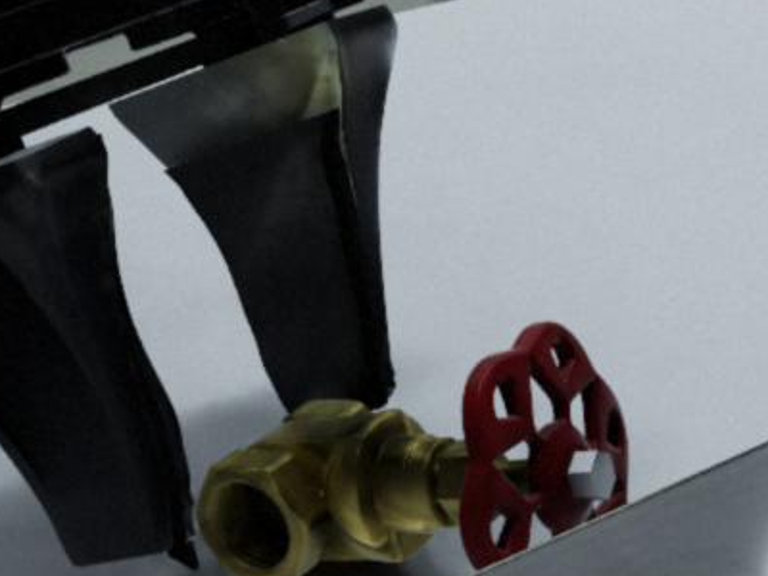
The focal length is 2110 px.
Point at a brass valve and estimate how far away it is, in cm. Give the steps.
Position in the image: (260, 521)
Opposite edges: (209, 550), (619, 406)
Size in the image = sqrt((619 - 209)**2 + (550 - 406)**2) = 435 px
Physical size ~ 7.7 cm
Depth = focal length * physical size / size in the image = 2110 * 7.7 / 435 = 37.3 cm
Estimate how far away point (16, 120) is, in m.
0.343
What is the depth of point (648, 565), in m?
0.170
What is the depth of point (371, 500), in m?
0.360
